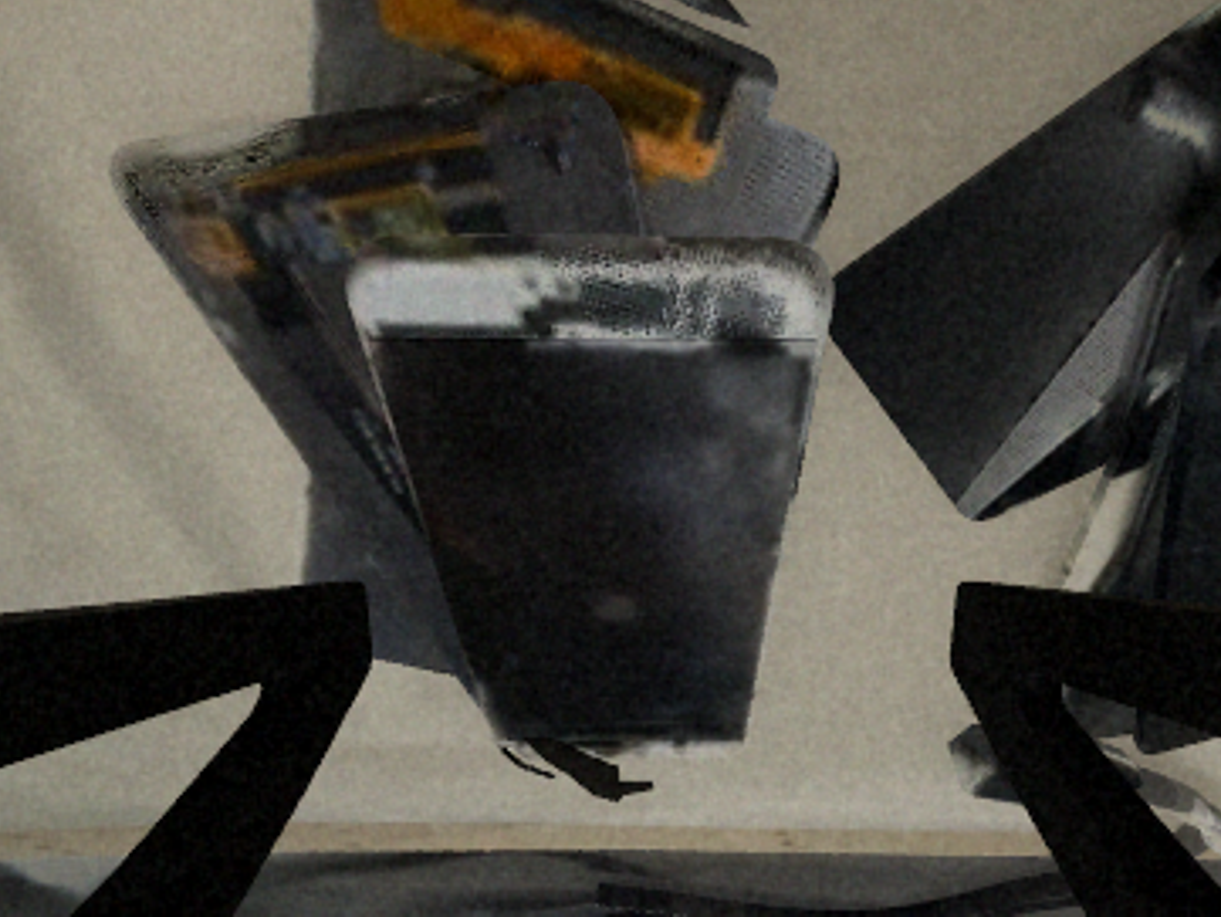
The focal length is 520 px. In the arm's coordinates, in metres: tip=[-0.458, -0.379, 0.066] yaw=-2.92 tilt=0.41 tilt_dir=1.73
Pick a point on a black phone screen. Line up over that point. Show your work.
Black phone screen: pixel (664, 516)
Spot straight below the gripper: (665, 498)
Error right in the image: about 0.000 m
Error up in the image: about -0.005 m
Image right, in the arm's axes = (cos(yaw), sin(yaw)) = (cos(-2.92), sin(-2.92)) = (-0.976, -0.220)
Image up, in the arm's axes = (-sin(yaw), cos(yaw)) = (0.220, -0.976)
Move = error right * image right + error up * image up = 0.000 * (-0.976, -0.220) + (-0.005) * (0.220, -0.976) = (-0.001, 0.005) m
Target = tip + move = (-0.458, -0.379) + (-0.001, 0.005) = (-0.459, -0.374) m
Distance to move = sqrt((-0.001)^2 + 0.005^2) = 0.005 m
Already lined up (within 0.02 m)? 0.005 < 0.02, so yes
